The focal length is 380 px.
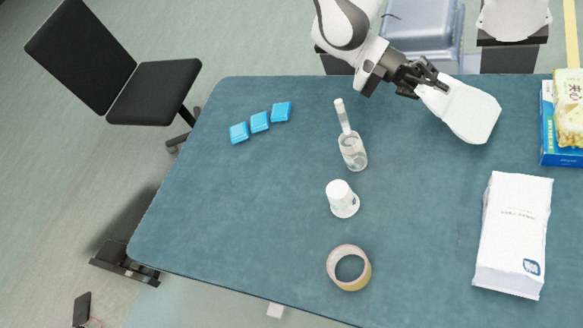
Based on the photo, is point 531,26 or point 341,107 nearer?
point 341,107

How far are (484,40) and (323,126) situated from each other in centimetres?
51.2

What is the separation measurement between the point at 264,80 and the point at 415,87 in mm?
584

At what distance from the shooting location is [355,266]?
0.855 m

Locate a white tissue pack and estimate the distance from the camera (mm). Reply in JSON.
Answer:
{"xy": [502, 241], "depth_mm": 679}

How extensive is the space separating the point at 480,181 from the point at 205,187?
2.451 feet

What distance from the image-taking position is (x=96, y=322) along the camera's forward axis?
1895mm

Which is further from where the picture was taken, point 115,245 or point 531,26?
point 115,245

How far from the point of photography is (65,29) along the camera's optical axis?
1776mm

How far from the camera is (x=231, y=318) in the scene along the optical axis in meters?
1.671

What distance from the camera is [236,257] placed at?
97.0 centimetres

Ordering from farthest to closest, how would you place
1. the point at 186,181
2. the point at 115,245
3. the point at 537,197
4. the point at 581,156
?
the point at 115,245 → the point at 186,181 → the point at 581,156 → the point at 537,197

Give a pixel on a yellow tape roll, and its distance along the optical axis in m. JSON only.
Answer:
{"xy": [345, 247], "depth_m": 0.836}

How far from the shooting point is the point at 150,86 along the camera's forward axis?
1.990 m

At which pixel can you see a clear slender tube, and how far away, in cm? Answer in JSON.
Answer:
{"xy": [342, 121], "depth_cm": 88.2}

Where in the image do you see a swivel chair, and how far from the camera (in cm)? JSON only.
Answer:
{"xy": [74, 34], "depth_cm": 181.4}

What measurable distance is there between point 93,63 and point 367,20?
65.70 inches

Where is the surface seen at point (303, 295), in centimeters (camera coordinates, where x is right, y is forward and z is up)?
(2.7, 85.8, -30.1)

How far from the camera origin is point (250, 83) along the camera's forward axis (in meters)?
1.330

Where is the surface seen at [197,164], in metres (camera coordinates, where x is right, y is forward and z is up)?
(-0.299, 1.198, -0.001)

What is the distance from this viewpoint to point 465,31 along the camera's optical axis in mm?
2126
